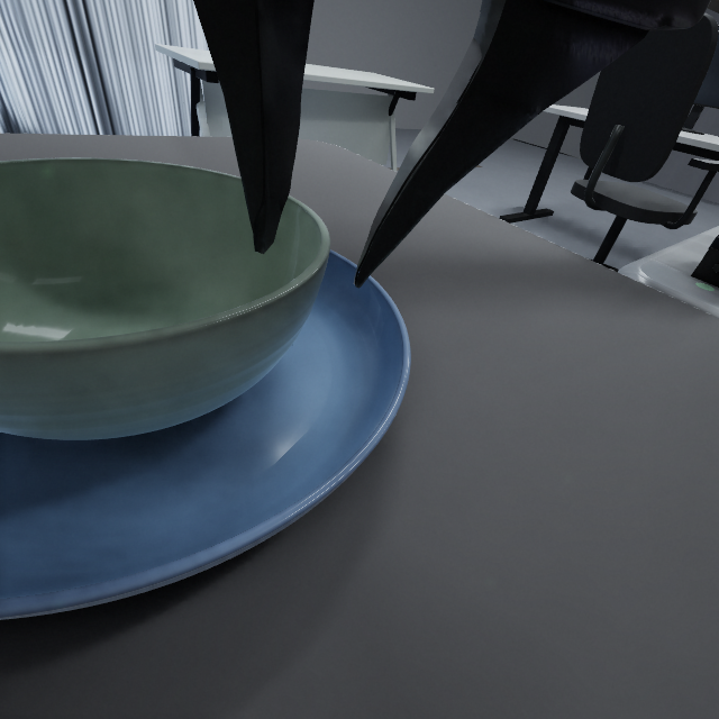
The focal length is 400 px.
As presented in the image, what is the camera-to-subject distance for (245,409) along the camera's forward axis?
146mm

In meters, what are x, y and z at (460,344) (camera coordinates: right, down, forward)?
(0.052, -0.008, 0.209)

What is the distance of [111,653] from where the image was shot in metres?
0.09

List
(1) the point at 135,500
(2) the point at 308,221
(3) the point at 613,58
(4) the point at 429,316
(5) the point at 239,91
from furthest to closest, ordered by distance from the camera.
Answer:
(4) the point at 429,316 → (2) the point at 308,221 → (1) the point at 135,500 → (5) the point at 239,91 → (3) the point at 613,58

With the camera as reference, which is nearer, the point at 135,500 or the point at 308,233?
the point at 135,500

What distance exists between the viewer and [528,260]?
1.042 ft

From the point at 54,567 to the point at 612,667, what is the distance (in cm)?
13.9

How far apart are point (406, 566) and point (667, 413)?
0.499ft

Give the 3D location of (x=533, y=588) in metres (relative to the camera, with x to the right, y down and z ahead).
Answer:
(0.049, 0.065, 0.115)

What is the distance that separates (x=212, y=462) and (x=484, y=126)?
116 millimetres

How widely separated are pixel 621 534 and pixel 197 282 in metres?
0.19

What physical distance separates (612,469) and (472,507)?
0.06m

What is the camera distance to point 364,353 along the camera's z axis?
17.4 cm

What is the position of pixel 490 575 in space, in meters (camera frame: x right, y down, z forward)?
(0.038, 0.062, 0.116)

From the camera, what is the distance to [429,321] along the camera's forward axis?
22.3cm

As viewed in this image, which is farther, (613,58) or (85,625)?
(85,625)

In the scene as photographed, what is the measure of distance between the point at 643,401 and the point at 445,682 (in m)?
0.16

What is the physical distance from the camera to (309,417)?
0.485 feet

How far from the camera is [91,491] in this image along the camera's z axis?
11.4cm

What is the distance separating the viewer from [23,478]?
0.375ft

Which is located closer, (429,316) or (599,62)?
(599,62)

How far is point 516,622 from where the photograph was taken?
107mm

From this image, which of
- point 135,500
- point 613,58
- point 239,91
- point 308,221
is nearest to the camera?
point 613,58
